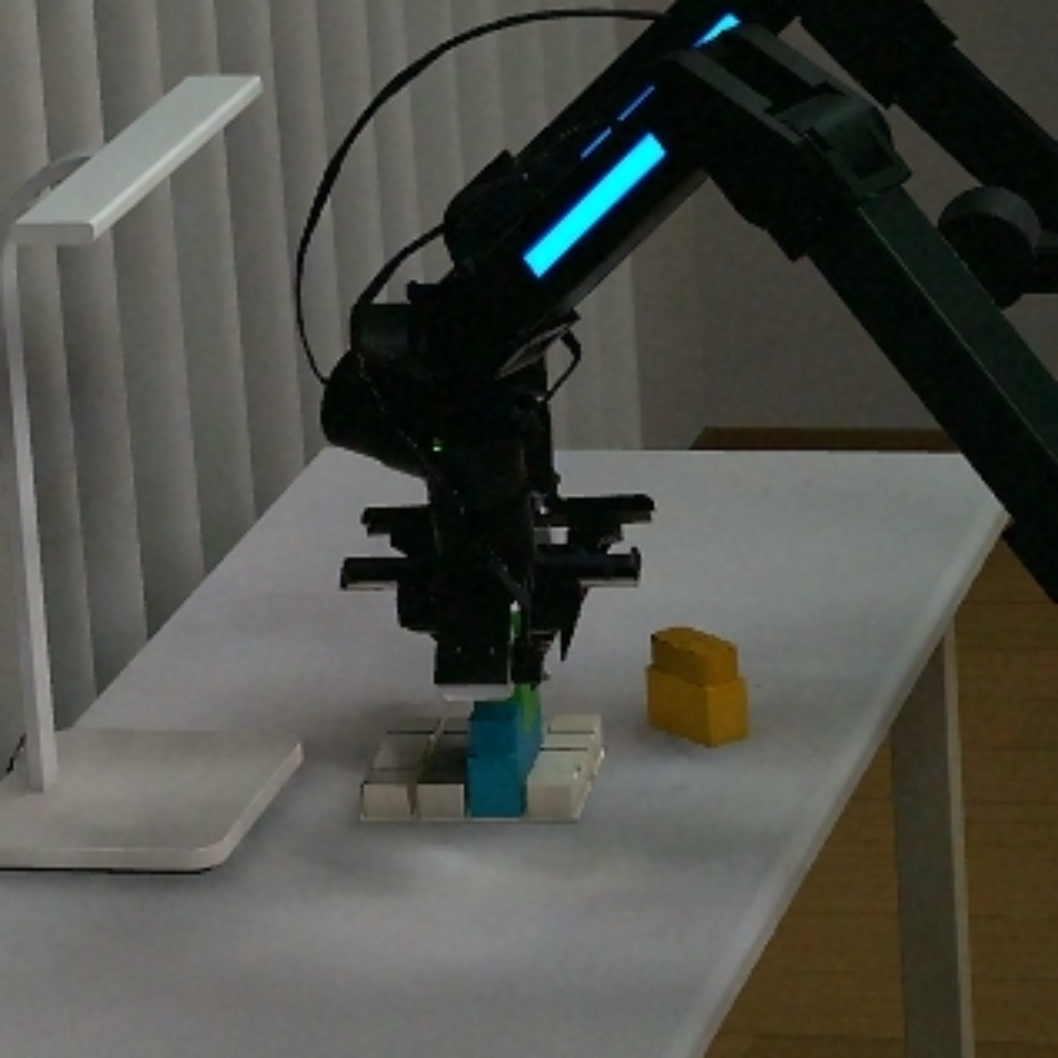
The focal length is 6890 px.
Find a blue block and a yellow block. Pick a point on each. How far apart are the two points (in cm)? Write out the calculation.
Blue block: pixel (508, 755), depth ≈ 397.8 cm
Yellow block: pixel (679, 682), depth ≈ 410.0 cm
Offset in the image plane ≈ 11.7 cm
Depth offset = 410.0 − 397.8 = 12.2 cm
Total distance = √(offset in the image plane² + depth offset²) = √(11.7² + 12.2²) = 16.9 cm
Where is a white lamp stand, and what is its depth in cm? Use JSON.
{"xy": [118, 822], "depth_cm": 399.1}
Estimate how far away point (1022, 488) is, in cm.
366.5
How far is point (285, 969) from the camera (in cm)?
378.9
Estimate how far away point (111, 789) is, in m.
4.05
